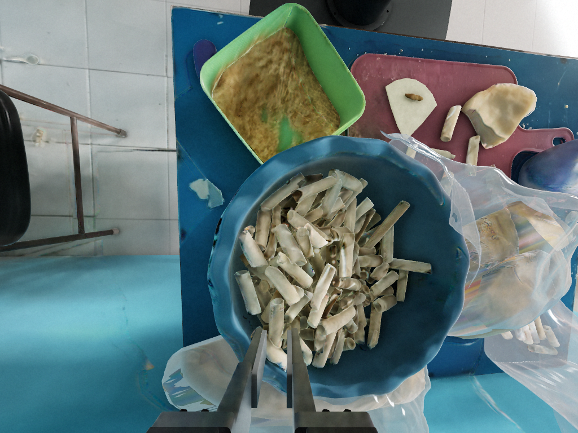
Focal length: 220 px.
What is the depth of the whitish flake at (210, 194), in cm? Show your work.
Real size ≈ 3.9 cm
Edge pixels: (196, 180), (220, 205)
Size in the image = √((220 − 196)² + (205 − 180)²) = 35 px
Distance = focal length × real size / size in the image = 220 × 3.9 / 35 = 24.5 cm
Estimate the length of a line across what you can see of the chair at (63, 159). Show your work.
Real size ≈ 42.5 cm
Edge pixels: (63, 107), (63, 242)
Size in the image = 242 − 107 = 135 px
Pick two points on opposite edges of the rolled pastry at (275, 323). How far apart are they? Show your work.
Real size ≈ 4.4 cm
Edge pixels: (275, 345), (277, 297)
Size in the image = √((277 − 275)² + (345 − 297)²) = 48 px
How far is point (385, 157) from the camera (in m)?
0.18
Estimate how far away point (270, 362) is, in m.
0.19
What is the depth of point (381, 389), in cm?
20.4
